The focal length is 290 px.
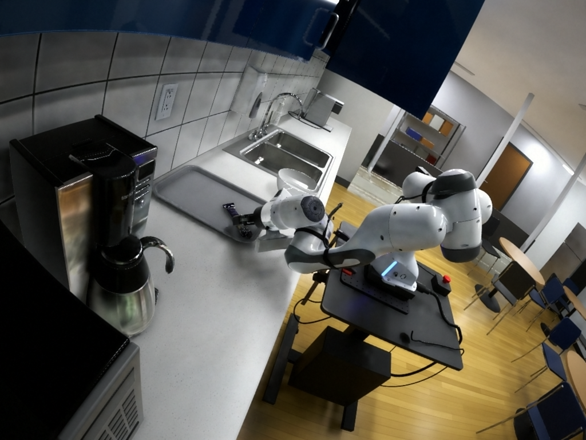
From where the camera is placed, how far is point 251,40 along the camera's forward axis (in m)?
0.337

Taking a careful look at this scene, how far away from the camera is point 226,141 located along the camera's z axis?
1.506 metres

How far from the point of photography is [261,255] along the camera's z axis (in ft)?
2.997

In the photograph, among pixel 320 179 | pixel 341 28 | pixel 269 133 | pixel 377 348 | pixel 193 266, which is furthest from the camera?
pixel 269 133

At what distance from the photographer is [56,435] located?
0.409ft

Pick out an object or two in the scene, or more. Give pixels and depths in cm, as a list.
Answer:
- steel coffee carafe (114, 284): 43.0 cm
- cupboard door (290, 23): 42.4 cm

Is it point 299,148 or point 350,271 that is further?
point 299,148

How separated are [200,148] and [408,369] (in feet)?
6.550

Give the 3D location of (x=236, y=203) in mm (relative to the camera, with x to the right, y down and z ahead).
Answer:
(-214, -64, 1083)

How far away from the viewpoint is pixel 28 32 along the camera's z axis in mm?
80

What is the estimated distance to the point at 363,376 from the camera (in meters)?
1.142

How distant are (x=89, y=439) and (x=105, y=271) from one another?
0.318 metres

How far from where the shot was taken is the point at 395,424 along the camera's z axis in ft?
4.613

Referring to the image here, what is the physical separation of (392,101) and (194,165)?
857mm

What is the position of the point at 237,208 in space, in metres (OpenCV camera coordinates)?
(-0.206, -0.041, 1.055)

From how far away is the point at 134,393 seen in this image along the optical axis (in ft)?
0.846

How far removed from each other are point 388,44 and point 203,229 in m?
0.956

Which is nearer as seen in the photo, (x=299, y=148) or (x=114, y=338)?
(x=114, y=338)
